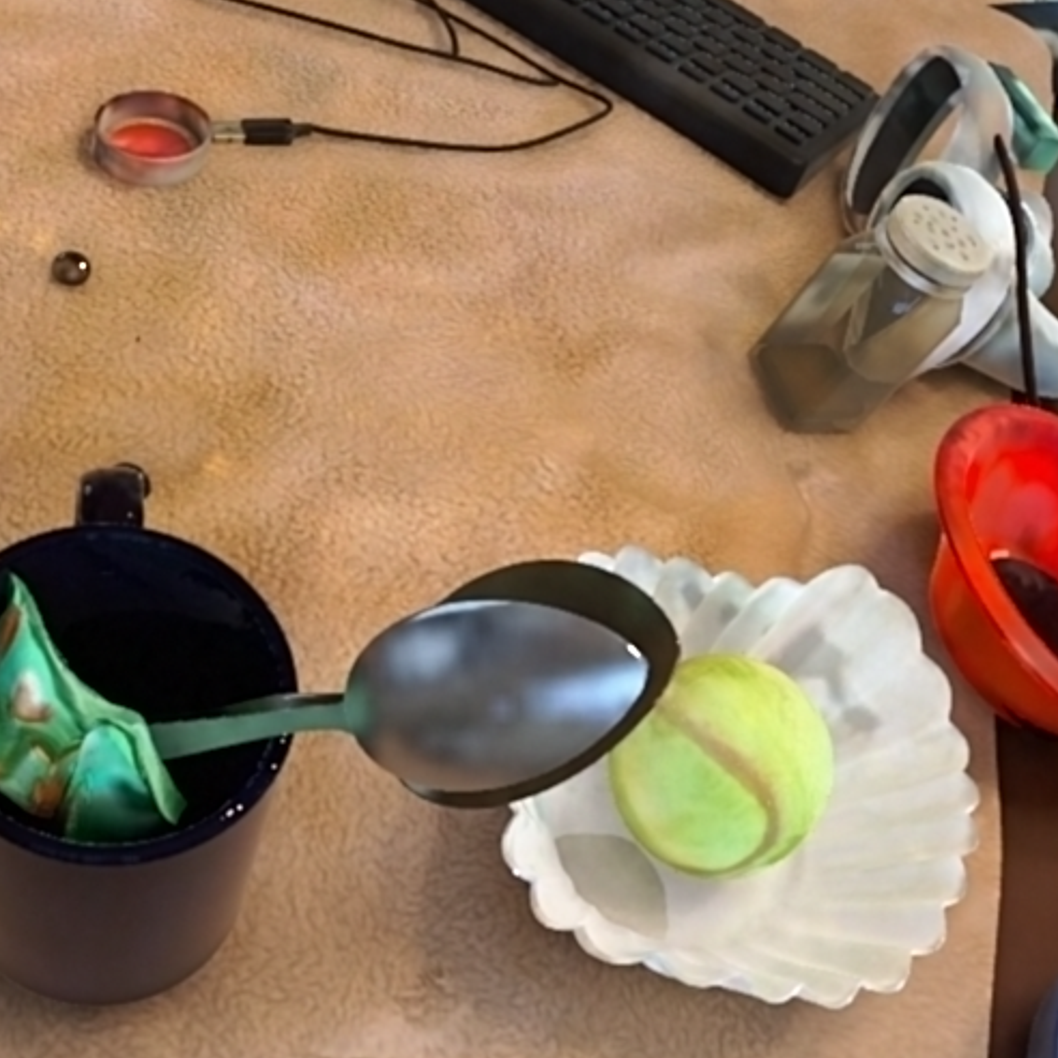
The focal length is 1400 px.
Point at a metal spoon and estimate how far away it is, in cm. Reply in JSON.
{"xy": [461, 689], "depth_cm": 23.5}
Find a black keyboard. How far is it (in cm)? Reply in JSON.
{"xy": [659, 59], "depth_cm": 60.0}
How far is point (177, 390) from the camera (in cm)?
43.1
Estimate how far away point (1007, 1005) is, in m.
0.44
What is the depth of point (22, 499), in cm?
39.2
